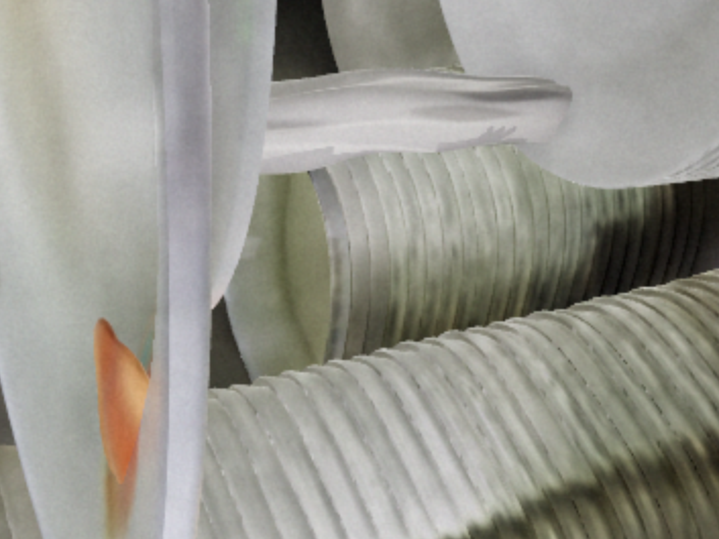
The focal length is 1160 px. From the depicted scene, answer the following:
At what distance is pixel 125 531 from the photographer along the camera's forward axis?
0.14 m

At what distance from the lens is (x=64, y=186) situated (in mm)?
231

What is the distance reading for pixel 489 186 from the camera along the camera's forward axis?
1.496 ft

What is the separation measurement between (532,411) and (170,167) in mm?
268

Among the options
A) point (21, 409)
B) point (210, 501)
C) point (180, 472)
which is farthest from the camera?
point (210, 501)

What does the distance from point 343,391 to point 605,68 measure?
15.3cm

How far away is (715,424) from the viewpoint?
33.1 centimetres

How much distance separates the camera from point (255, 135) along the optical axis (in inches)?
5.07

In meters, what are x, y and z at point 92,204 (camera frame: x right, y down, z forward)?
(-0.049, -0.012, 0.215)

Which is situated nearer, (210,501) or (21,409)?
(21,409)

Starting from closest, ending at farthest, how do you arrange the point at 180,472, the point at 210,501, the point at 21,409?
1. the point at 180,472
2. the point at 21,409
3. the point at 210,501

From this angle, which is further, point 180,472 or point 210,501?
point 210,501

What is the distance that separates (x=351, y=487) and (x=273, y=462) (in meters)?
0.02

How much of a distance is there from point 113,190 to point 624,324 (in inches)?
8.18

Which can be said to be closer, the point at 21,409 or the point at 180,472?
the point at 180,472

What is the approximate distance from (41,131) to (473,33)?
0.26 metres

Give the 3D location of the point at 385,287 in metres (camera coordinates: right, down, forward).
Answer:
(0.010, 0.007, 0.441)

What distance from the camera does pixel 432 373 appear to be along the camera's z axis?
0.34 metres

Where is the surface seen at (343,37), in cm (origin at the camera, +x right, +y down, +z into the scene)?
(-1.0, -14.3, 72.3)

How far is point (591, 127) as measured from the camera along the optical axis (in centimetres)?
39.8

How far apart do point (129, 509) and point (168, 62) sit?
0.08 metres

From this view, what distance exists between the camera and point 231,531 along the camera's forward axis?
29.4cm

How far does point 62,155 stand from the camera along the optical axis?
0.23 metres
